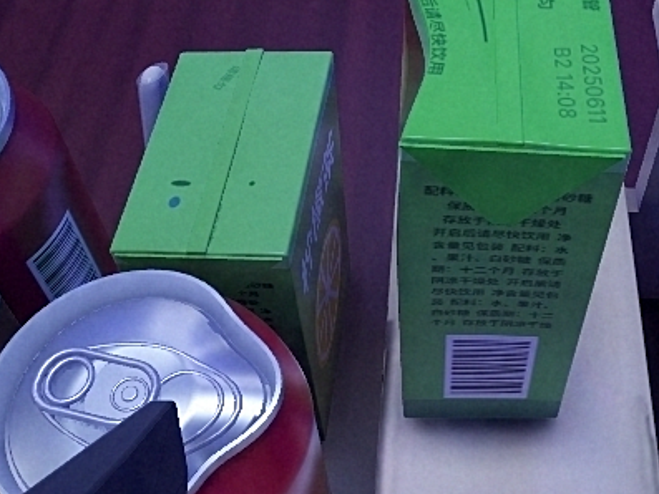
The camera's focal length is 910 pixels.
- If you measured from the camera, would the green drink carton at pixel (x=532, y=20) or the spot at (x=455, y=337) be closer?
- The green drink carton at pixel (x=532, y=20) is closest.
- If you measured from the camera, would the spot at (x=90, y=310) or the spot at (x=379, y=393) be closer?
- The spot at (x=90, y=310) is closest.
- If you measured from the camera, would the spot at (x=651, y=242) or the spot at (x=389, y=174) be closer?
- The spot at (x=651, y=242) is closest.
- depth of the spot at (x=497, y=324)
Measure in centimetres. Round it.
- Its depth is about 19 cm.
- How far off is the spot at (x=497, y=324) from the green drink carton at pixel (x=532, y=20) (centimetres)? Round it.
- Close to 7 cm.
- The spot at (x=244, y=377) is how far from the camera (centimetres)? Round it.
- 19 cm from the camera.
